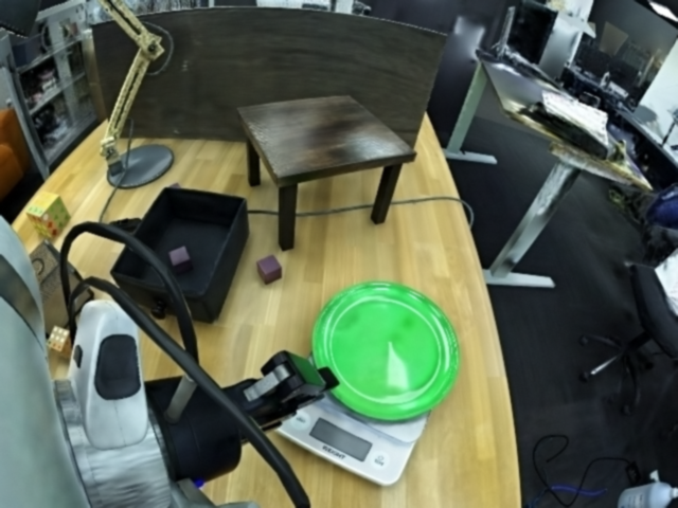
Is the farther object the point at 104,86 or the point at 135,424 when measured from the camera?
the point at 104,86

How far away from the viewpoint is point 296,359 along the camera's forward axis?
21.0 cm

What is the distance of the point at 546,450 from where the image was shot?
3.022 ft

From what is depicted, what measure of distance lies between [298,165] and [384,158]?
0.114m

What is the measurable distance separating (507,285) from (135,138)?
162.0 cm

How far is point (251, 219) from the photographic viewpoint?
19.56 inches

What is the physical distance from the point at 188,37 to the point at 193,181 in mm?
283

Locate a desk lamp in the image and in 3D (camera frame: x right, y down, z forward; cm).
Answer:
(111, 150), at (-42.1, -19.2, 47.1)

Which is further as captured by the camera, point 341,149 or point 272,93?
point 272,93

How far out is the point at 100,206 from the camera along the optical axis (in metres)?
0.469

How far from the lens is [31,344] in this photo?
0.060 meters

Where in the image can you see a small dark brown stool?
(314, 133)

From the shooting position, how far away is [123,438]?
10.9 cm

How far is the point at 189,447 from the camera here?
139 millimetres

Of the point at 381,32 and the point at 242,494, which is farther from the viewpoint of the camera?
the point at 381,32

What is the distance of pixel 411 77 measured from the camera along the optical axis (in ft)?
1.717

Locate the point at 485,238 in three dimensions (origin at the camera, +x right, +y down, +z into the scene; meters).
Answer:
(0.807, -0.085, 1.643)

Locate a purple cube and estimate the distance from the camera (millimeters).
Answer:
(181, 257), 389 millimeters

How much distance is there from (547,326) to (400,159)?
1.379 metres

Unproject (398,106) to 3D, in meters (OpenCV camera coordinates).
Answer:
(0.116, -0.286, 0.569)

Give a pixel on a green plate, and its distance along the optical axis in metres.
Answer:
[395,323], 0.375 metres
